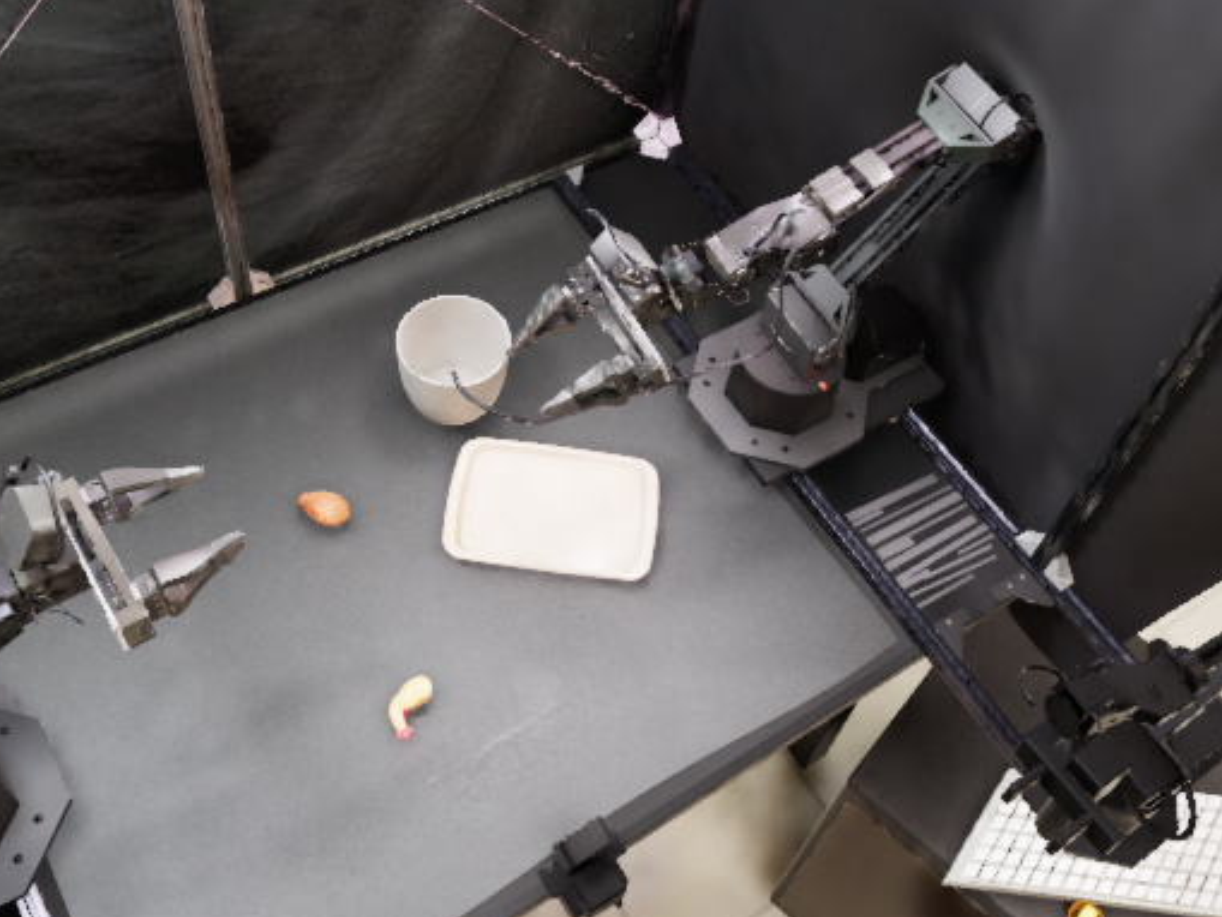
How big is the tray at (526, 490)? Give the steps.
Actual size ~ 22.6 cm
Opposite edges: (449, 494), (657, 524)
Size in the image = sqrt((657 - 449)**2 + (524 - 494)**2) = 210 px
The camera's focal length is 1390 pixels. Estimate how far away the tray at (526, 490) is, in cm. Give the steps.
Depth = focal length * actual size / size in the image = 1390 * 22.6 / 210 = 149.6 cm
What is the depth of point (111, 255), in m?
1.478
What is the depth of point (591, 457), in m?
1.550
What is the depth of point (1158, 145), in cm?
117.5
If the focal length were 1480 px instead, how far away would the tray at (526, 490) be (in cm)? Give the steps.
Depth = focal length * actual size / size in the image = 1480 * 22.6 / 210 = 159.3 cm
